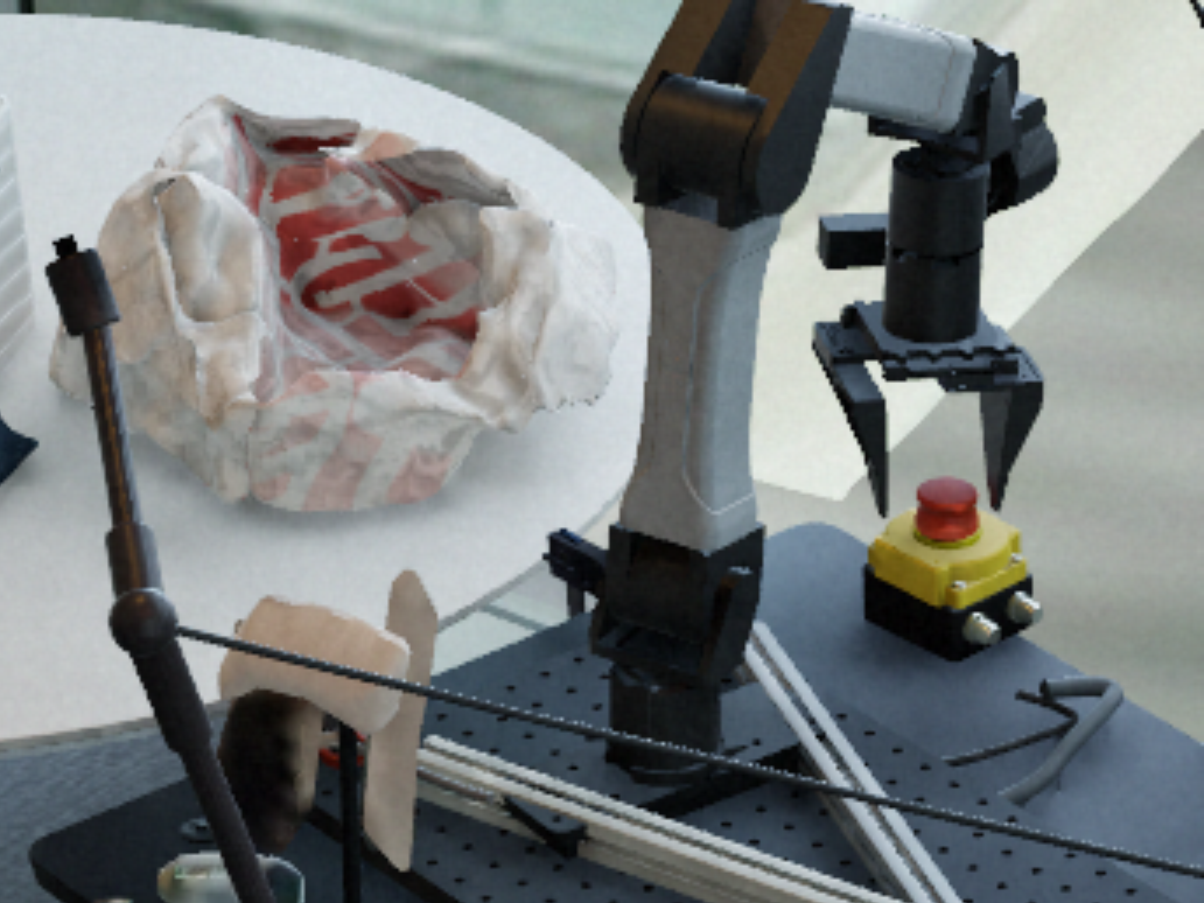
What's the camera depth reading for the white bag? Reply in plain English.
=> It's about 4.54m away.
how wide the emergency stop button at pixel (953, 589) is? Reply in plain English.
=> About 0.10m, judging by the image.
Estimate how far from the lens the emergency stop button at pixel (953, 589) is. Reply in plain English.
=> Somewhere near 4.23m.
